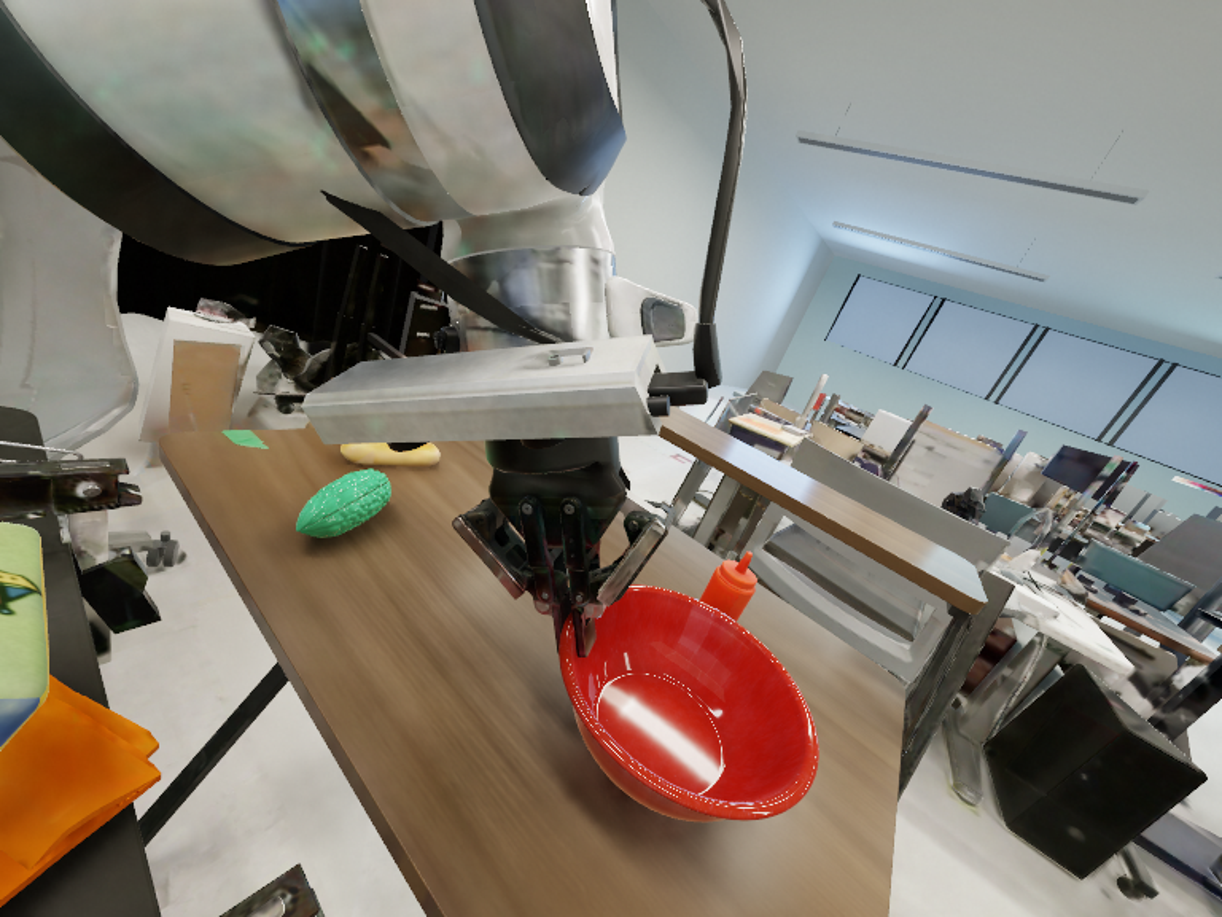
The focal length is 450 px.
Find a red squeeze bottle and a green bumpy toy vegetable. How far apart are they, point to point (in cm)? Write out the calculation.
Red squeeze bottle: pixel (732, 593), depth ≈ 36.0 cm
Green bumpy toy vegetable: pixel (323, 515), depth ≈ 34.7 cm
Difference in the image plane ≈ 32.2 cm
Depth difference = 36.0 - 34.7 = 1.3 cm
Distance = √(difference in the image plane² + depth difference²) = √(32.2² + 1.3²) = 32.2 cm
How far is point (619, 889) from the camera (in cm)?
22.6
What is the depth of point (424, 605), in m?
0.342
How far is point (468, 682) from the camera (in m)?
0.298
